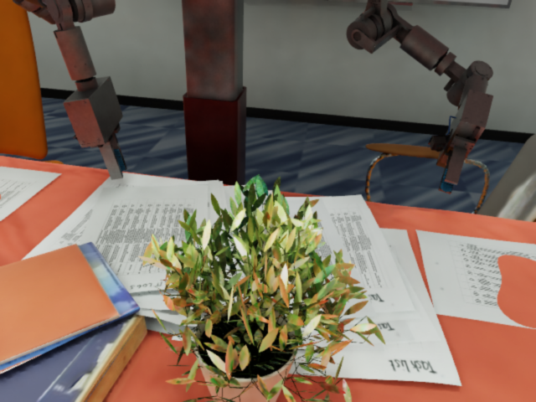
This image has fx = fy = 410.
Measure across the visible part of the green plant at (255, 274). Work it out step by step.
Physical span ~ 20.2 cm
Opposite edges: (235, 182), (281, 388)
Span in pixels = sqrt((281 - 235)**2 + (388 - 182)**2) = 211 px
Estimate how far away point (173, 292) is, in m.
0.60
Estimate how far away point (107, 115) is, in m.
0.76
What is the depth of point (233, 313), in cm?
35.3
